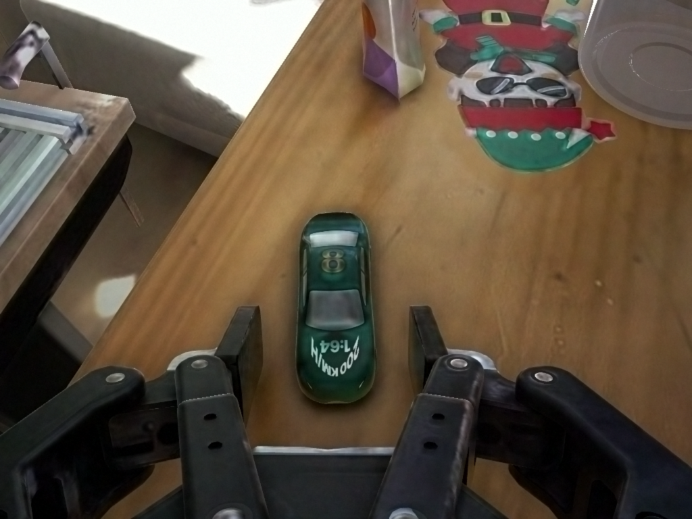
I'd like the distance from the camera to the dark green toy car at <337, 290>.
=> Maybe 185 mm.
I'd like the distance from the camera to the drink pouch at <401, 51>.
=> Maybe 244 mm.
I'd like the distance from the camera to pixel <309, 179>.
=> Maybe 238 mm.
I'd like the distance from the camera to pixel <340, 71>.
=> Maybe 278 mm.
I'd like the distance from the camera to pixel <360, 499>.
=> Maybe 93 mm.
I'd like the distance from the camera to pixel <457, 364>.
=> Maybe 131 mm.
